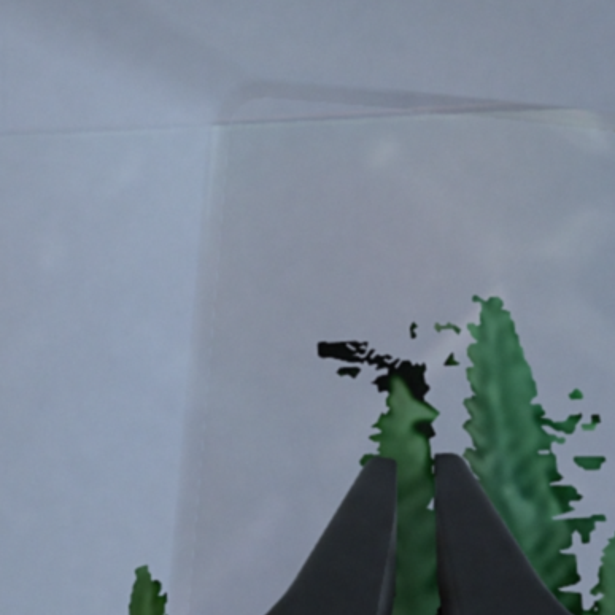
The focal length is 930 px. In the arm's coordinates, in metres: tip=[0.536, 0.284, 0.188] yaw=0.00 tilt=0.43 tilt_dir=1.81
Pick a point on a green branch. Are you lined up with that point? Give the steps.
Green branch: at (143, 591)
Spot straight below the gripper: (468, 324)
Gap right in the image ≈ -0.048 m
Gap up in the image ≈ -0.029 m
Image right, in the arm's axes = (cos(yaw), sin(yaw)) = (cos(0.00), sin(0.00)) = (1.000, 0.000)
Image up, in the arm's axes = (-sin(yaw), cos(yaw)) = (0.000, 1.000)
Move = gap right * image right + gap up * image up = -0.048 * (1.000, 0.000) + (-0.029) * (0.000, 1.000) = (-0.048, -0.029) m
Goal = tip + move = (0.536, 0.284) + (-0.048, -0.029) = (0.488, 0.255) m
Distance to move = sqrt((-0.048)^2 + (-0.029)^2) = 0.056 m
Lined up (within 0.02 m)? 0.056 >= 0.02, so no
